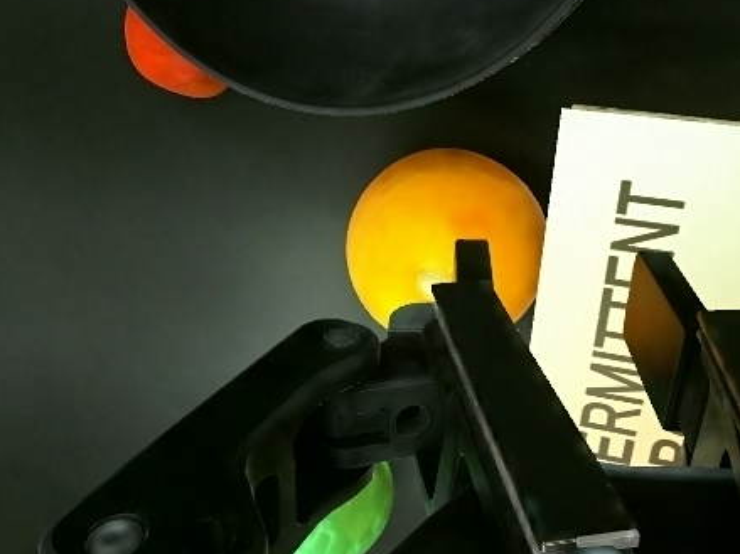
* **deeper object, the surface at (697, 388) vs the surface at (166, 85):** surface at (166, 85)
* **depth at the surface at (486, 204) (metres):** 0.261
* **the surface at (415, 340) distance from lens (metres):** 0.130
